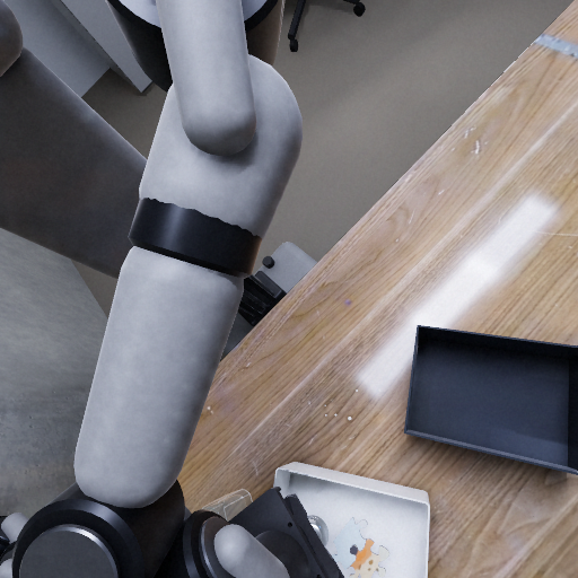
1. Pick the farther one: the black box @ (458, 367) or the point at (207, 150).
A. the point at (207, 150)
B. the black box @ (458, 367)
B.
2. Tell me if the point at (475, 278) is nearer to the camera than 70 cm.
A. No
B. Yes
B.
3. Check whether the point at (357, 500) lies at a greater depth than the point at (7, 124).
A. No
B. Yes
B.
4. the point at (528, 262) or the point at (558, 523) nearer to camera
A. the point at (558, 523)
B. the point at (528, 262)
A.
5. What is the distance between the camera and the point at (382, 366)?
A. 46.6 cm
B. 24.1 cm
A.
